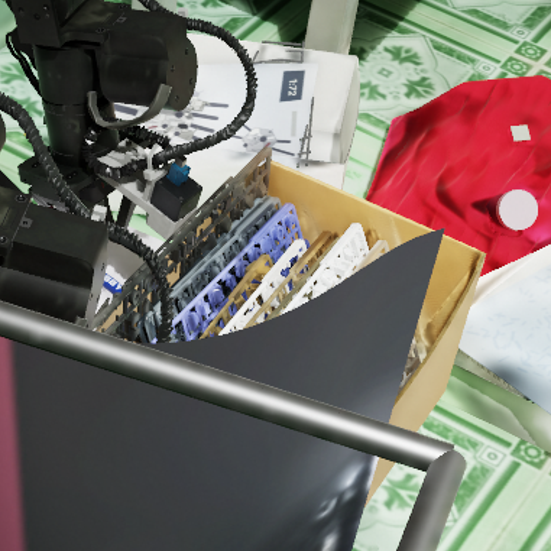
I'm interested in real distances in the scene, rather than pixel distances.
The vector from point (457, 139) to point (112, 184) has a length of 0.81 m.
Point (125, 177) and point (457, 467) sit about 0.76 m from each other.
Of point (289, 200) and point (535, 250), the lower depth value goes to point (289, 200).
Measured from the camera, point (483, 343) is 1.76 m away.
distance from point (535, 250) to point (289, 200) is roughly 0.64 m
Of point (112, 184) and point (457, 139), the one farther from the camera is point (457, 139).
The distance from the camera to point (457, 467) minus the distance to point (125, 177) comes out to -0.72 m.
